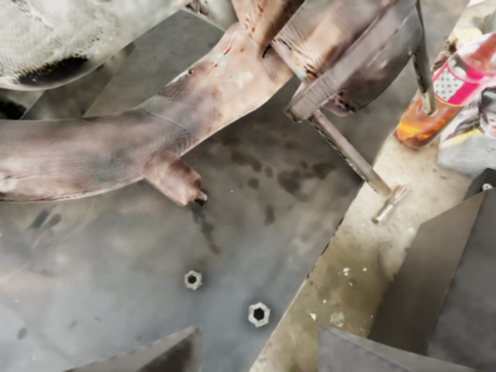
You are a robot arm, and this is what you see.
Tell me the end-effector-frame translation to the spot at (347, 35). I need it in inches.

Right: 1.6 inches, up: 4.6 inches, forward: 1.6 inches.

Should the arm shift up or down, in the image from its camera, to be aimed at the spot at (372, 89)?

Up.

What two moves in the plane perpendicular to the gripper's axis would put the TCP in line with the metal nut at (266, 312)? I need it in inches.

Right: 0.3 inches, down: 0.7 inches.

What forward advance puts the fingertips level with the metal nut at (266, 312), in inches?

2.3 inches.

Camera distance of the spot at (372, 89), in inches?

5.2 inches.

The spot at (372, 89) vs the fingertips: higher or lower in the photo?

Higher.

